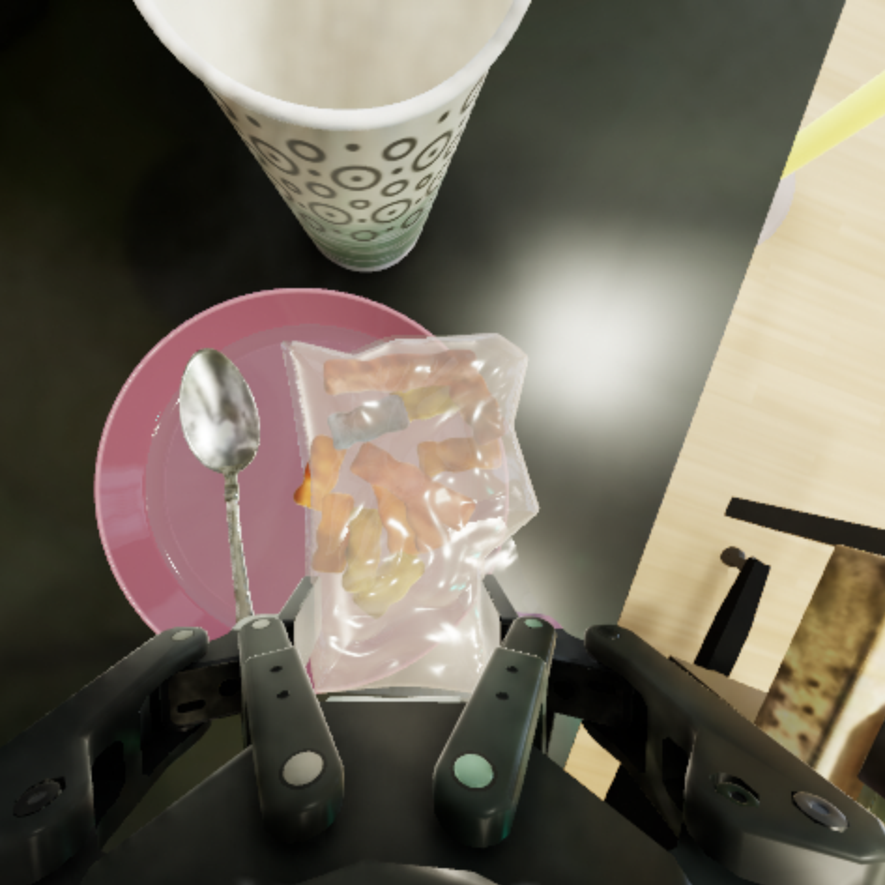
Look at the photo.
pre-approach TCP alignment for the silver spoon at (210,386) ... left: 91 millimetres, up: 88 millimetres
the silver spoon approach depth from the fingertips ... 30 millimetres
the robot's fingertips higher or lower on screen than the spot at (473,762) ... higher
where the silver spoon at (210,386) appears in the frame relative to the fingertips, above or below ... above
